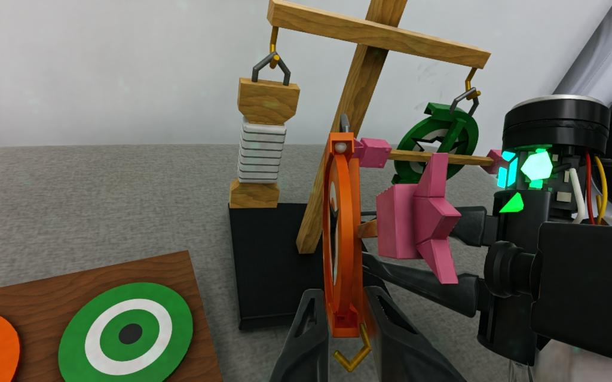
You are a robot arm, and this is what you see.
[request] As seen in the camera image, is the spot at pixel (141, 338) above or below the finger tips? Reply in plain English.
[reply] The spot at pixel (141, 338) appears below the finger tips in the camera image.
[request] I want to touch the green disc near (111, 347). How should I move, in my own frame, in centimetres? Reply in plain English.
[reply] Looks like 10.2 cm to the left, 5.4 cm down and 4.0 cm forward.
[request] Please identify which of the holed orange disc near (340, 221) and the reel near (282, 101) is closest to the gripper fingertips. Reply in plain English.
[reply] My pick is the holed orange disc.
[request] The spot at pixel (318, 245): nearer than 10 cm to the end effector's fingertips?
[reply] no
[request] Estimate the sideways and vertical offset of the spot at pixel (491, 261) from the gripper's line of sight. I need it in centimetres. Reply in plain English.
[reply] Roughly 4.4 cm to the right and 0.7 cm up.
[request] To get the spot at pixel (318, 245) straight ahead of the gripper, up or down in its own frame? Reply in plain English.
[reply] In the end effector's frame, the vertical direction toward the spot at pixel (318, 245) is down.
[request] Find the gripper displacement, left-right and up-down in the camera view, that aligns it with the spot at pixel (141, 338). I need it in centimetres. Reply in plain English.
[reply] Move 9.1 cm to the left and 5.4 cm down to align with the spot at pixel (141, 338).
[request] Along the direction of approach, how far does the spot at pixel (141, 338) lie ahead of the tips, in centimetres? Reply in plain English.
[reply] The spot at pixel (141, 338): 4.6 cm.
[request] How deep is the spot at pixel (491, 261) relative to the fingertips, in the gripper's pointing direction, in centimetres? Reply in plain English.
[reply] Roughly 0.5 cm.
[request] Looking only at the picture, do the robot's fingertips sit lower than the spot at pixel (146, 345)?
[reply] No.
